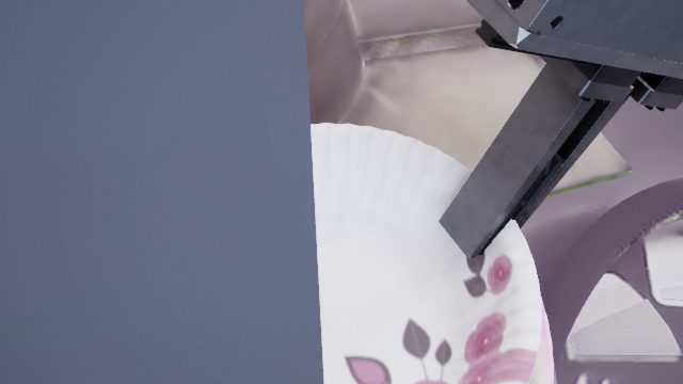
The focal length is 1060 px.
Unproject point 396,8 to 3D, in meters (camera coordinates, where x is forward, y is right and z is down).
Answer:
(0.595, 0.031, -0.104)

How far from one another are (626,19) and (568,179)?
0.705 feet

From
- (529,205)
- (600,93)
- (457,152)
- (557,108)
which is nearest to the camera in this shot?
(600,93)

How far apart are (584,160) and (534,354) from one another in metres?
0.192

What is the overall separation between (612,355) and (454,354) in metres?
0.109

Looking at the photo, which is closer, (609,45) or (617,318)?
(609,45)

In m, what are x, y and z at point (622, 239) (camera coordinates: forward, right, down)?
(0.462, 0.123, 0.021)

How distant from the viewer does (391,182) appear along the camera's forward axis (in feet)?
1.378

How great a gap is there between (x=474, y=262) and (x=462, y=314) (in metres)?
0.020

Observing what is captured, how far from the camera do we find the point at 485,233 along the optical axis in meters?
0.384

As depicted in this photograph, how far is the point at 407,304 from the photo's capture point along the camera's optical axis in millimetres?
409

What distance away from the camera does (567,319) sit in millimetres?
445

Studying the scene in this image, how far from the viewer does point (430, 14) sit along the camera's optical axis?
1.935 feet

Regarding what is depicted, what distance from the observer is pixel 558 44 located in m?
0.297

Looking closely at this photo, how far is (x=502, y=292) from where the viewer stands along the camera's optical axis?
38.2 centimetres

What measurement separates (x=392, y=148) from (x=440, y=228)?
0.120 ft

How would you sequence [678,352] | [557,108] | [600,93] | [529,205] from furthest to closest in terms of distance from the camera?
1. [678,352]
2. [529,205]
3. [557,108]
4. [600,93]

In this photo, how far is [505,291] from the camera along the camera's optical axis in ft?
1.247

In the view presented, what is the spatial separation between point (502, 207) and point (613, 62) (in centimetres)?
7.7

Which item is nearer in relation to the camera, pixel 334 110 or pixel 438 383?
pixel 438 383

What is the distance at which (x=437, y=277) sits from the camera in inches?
16.22

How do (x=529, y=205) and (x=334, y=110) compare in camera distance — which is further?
(x=334, y=110)

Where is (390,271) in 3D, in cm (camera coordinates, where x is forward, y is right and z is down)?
(41.8, 1.9, 3.1)
